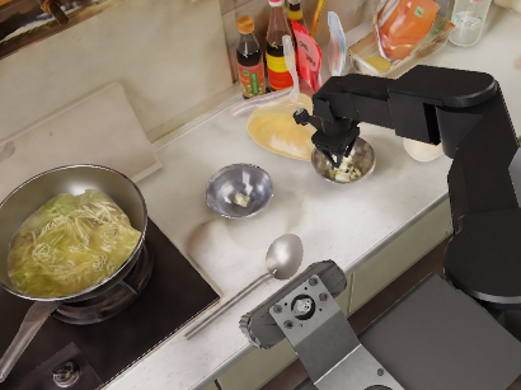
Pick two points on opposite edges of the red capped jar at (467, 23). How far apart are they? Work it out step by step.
Actual size ≈ 13.0 cm
Edge pixels: (463, 45), (473, 0)
Size in pixels = √((473 − 463)² + (45 − 0)²) = 46 px
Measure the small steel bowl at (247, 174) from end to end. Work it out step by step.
Actual size ≈ 14.1 cm
Edge pixels: (217, 213), (261, 169)
Size in pixels = √((261 − 217)² + (213 − 169)²) = 62 px
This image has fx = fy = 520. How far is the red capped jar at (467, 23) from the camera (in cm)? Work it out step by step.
Depth = focal length × actual size ÷ size in pixels = 520 × 13.0 ÷ 46 = 147.0 cm
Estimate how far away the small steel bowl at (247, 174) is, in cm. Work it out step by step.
Depth = focal length × actual size ÷ size in pixels = 520 × 14.1 ÷ 62 = 118.3 cm
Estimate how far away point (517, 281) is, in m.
0.468
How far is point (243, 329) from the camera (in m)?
0.425
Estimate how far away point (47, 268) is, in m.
0.990
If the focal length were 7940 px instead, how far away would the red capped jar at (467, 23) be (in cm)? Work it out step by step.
Depth = focal length × actual size ÷ size in pixels = 7940 × 13.0 ÷ 46 = 2243.9 cm
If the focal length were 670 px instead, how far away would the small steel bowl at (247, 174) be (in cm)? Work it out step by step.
Depth = focal length × actual size ÷ size in pixels = 670 × 14.1 ÷ 62 = 152.4 cm
